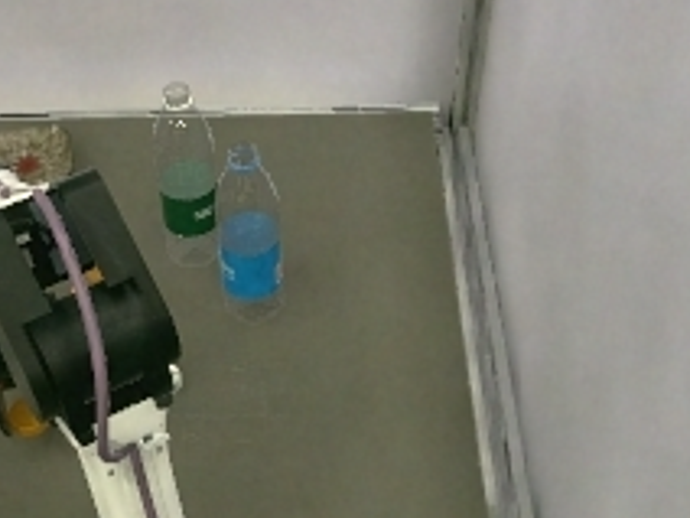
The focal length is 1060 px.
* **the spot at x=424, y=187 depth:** 128 cm
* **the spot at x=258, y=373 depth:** 108 cm
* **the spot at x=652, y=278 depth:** 70 cm
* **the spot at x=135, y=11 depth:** 131 cm
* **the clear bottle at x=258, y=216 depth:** 102 cm
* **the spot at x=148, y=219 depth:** 124 cm
